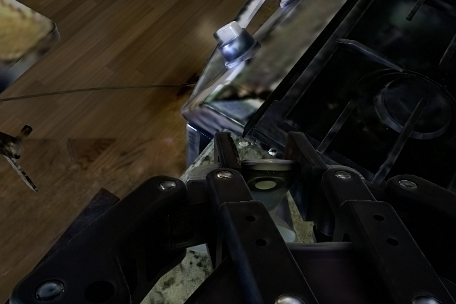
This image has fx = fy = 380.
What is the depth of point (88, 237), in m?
0.091
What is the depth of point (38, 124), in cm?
146.8
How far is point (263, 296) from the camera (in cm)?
7.0
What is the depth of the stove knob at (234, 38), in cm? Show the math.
True size: about 3.9 cm
Edges: (218, 49), (247, 31)
Size in the image = sqrt((247 - 218)^2 + (49 - 31)^2) = 34 px
Distance = focal length * true size / size in the image = 380 * 3.9 / 34 = 43.6 cm
